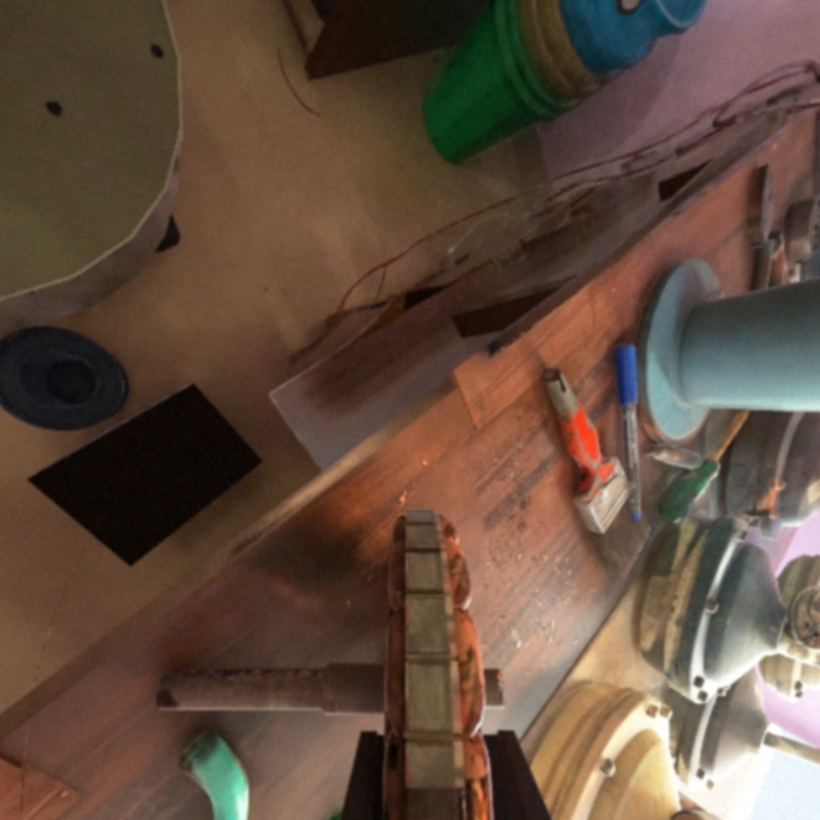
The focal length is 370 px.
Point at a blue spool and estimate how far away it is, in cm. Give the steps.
Pixel: (47, 358)
Endpoints: (56, 327), (56, 430)
Size in pixels = 430 − 327 = 103 px
Actual size ≈ 15.2 cm
Depth = focal length × actual size / size in pixels = 370 × 15.2 / 103 = 54.6 cm
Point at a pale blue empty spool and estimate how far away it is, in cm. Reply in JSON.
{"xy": [817, 356], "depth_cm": 23.4}
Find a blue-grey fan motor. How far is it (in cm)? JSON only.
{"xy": [704, 626], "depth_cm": 31.0}
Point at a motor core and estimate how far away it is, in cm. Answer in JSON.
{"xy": [415, 689], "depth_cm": 8.0}
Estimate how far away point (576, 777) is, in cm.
26.0
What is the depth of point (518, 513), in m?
0.245
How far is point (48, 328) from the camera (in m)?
0.536
